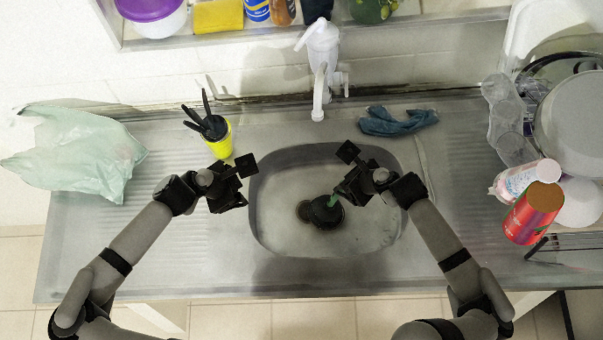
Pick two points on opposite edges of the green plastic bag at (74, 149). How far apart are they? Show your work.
Actual span ≈ 21.2 cm
Endpoints: (65, 190), (83, 111)
Apparent span = √((83 - 65)² + (190 - 111)²) = 81 px
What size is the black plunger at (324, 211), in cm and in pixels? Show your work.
Actual span ≈ 9.3 cm
Endpoints: (321, 195), (329, 229)
Apparent span = √((329 - 321)² + (229 - 195)²) = 35 px
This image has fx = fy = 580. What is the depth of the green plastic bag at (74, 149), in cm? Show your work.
Depth = focal length · actual span / apparent span = 580 · 21.2 / 81 = 151.8 cm
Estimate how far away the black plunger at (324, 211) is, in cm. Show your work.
Depth = focal length · actual span / apparent span = 580 · 9.3 / 35 = 154.1 cm
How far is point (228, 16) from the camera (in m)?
1.321
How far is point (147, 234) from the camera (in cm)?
104.6
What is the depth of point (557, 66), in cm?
128.6
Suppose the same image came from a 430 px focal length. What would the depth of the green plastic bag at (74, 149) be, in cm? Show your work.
Depth = focal length · actual span / apparent span = 430 · 21.2 / 81 = 112.5 cm
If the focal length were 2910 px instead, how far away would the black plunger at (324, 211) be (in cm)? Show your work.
Depth = focal length · actual span / apparent span = 2910 · 9.3 / 35 = 773.2 cm
